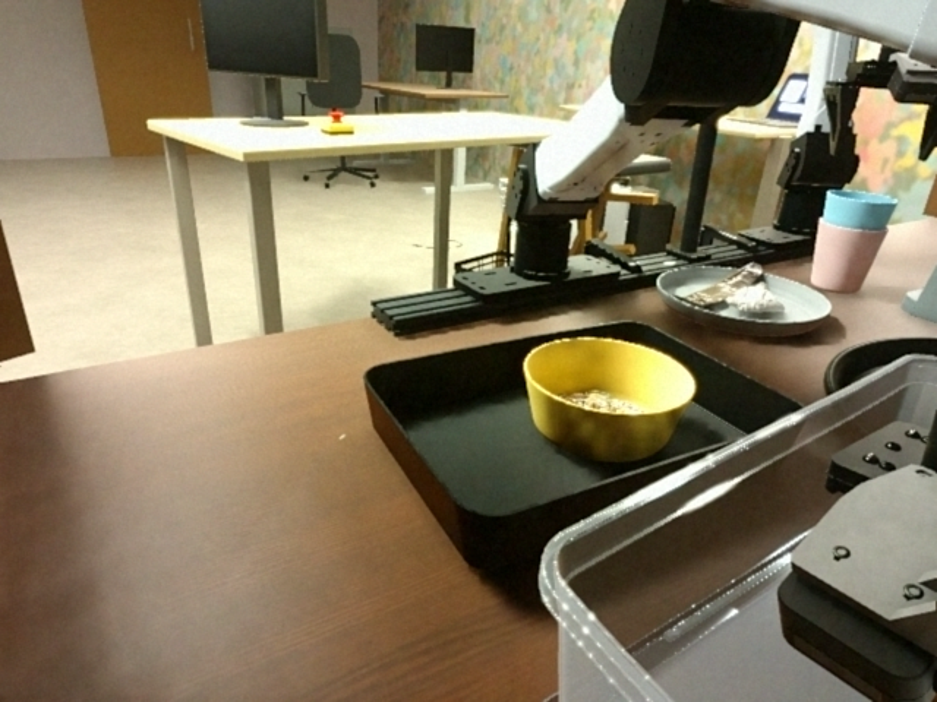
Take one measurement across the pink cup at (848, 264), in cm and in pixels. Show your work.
Real span ≈ 8.3 cm
Edges: (844, 293), (853, 229)
Span in the image = √((853 - 844)² + (293 - 229)²) = 65 px
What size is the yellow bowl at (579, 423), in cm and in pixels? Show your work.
Real span ≈ 10.3 cm
Edges: (528, 389), (683, 411)
Span in the image = √((683 - 528)² + (411 - 389)²) = 157 px
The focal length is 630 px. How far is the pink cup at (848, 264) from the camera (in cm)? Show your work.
Depth = focal length × real span / span in the image = 630 × 8.3 / 65 = 80.4 cm
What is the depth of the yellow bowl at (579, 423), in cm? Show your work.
Depth = focal length × real span / span in the image = 630 × 10.3 / 157 = 41.3 cm
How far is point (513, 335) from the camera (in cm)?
63.2
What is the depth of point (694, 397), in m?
0.512
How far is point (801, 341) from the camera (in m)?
0.652
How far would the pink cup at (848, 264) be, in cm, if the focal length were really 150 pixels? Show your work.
Depth = focal length × real span / span in the image = 150 × 8.3 / 65 = 19.2 cm
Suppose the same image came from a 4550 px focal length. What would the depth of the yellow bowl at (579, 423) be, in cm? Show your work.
Depth = focal length × real span / span in the image = 4550 × 10.3 / 157 = 298.5 cm
